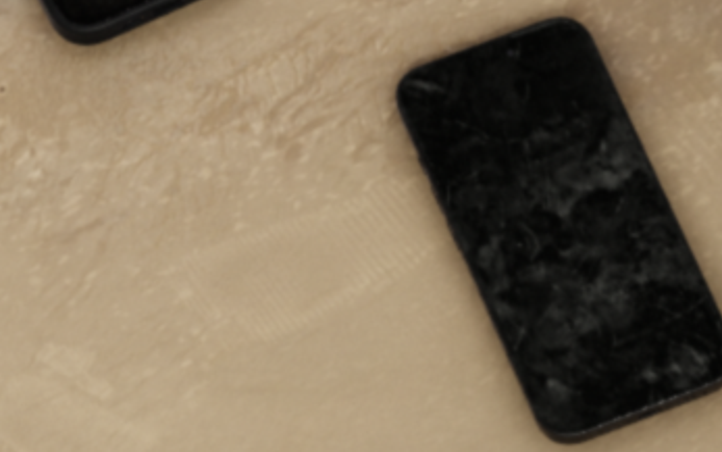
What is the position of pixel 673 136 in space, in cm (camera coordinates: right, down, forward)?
(10.6, -3.0, 192.1)

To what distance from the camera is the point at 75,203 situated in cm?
191.3

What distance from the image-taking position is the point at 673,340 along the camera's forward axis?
6.154 ft

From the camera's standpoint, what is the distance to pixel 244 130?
1925 mm

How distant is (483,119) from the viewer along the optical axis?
1.91 metres

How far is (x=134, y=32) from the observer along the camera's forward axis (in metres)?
1.94

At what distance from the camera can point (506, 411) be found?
1.88 meters

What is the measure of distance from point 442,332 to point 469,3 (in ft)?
0.41

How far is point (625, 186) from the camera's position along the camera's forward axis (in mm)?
1900

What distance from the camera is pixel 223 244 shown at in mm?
1905

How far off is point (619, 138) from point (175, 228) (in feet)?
0.50

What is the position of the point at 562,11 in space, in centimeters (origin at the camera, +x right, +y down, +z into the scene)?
(6.9, -7.4, 194.3)

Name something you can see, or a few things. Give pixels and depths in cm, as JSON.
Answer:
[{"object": "black phone", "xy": [546, 186], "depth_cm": 190.1}]
